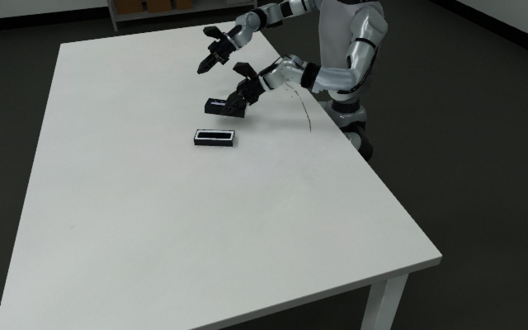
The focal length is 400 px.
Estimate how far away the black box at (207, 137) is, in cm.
104.8
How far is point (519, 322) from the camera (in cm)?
148.2
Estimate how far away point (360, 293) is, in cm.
159.4
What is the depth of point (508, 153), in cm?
226.4
